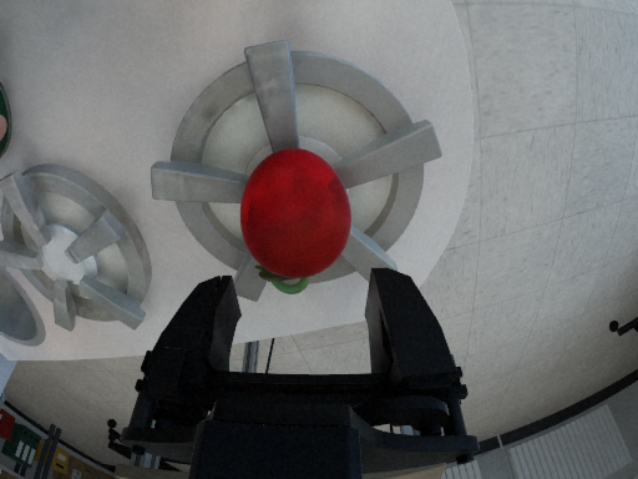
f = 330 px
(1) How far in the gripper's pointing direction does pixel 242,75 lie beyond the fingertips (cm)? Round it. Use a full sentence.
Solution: Only counting the approach direction, pixel 242,75 is forward of the fingertip plane by 6 cm.
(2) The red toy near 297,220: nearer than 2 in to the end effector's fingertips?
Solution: yes
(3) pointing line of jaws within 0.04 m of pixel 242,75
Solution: no
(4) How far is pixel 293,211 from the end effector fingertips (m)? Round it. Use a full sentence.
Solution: The Euclidean distance from the gripper fingertips to pixel 293,211 is 0.03 m.
